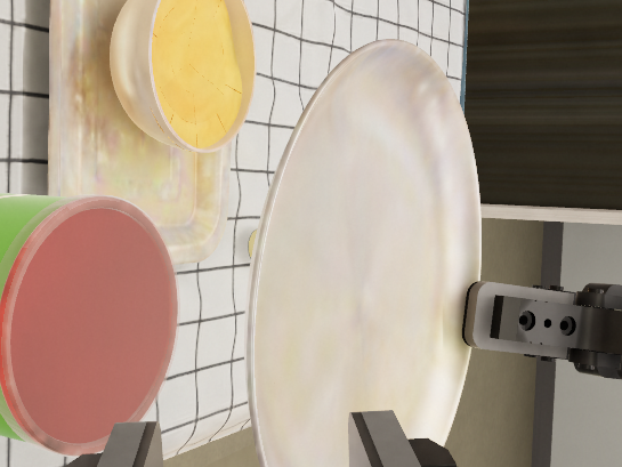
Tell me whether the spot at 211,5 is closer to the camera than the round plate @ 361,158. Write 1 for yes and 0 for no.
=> 0
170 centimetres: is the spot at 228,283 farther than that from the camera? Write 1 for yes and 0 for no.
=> 0
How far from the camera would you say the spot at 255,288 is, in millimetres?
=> Around 204 millimetres.
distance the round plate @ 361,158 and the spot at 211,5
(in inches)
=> Around 15.4 inches.
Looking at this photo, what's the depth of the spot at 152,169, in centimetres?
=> Around 65.4 centimetres.
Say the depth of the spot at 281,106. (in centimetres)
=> Around 80.0 centimetres.
